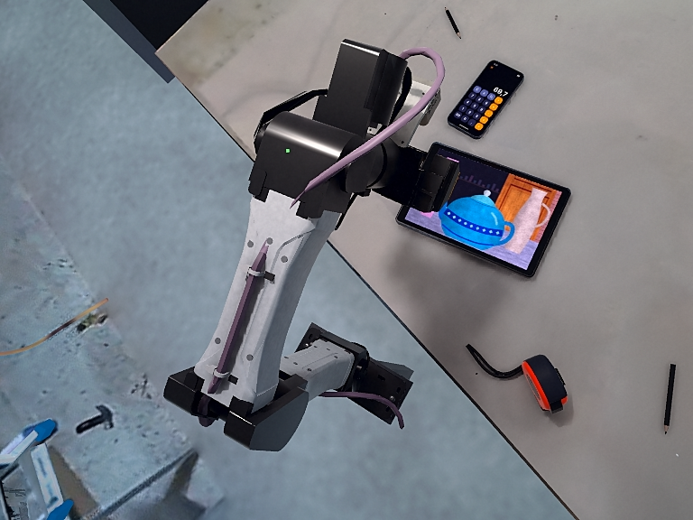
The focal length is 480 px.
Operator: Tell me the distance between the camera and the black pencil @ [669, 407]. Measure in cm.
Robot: about 72.2 centimetres
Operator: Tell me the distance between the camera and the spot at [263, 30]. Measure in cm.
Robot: about 106.1 centimetres
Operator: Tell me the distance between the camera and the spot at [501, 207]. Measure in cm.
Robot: about 83.9 centimetres
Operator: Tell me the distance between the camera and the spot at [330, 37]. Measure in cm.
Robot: about 101.7 centimetres
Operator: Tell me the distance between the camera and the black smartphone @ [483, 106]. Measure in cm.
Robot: about 89.3 centimetres
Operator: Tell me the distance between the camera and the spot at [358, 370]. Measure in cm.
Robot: about 70.9 centimetres
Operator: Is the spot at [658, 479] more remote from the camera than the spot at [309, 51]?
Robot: no
